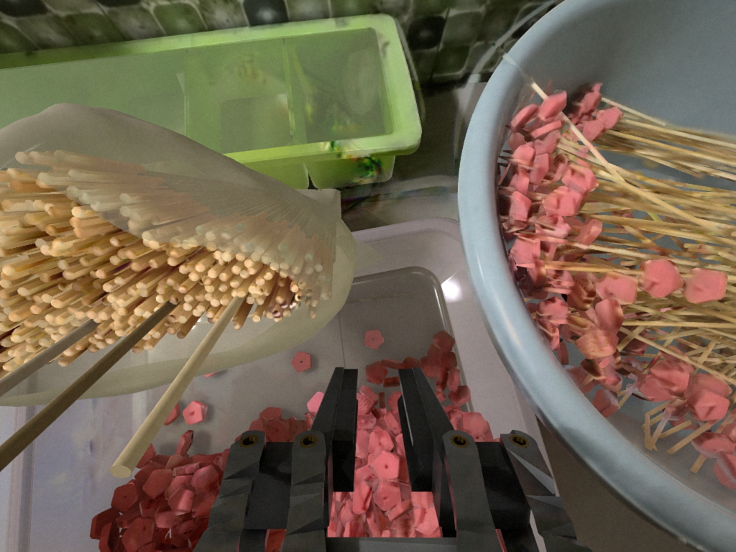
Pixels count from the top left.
Input: Could you estimate how far the wooden stick at x=94, y=374 is from the camera?
[1] 0.06 m
[2] 0.12 m
[3] 0.25 m
Output: 1
Input: Could you estimate how far the surface at x=3, y=255 is from the camera?
[1] 0.04 m
[2] 0.02 m
[3] 0.07 m
Output: 3
Input: Could you estimate how far the surface at x=250, y=522 is from the camera?
[1] 0.10 m
[2] 0.07 m
Output: 1
Input: Could you estimate how far the surface at x=685, y=333 is from the camera?
[1] 0.43 m
[2] 0.16 m
[3] 0.26 m
[4] 0.10 m
Output: 2
Input: Could you estimate how far the surface at x=551, y=218 is from the camera?
[1] 0.15 m
[2] 0.07 m
Output: 1
Input: Could you estimate how far the surface at x=341, y=440 is from the camera?
[1] 0.15 m
[2] 0.11 m
Output: 2
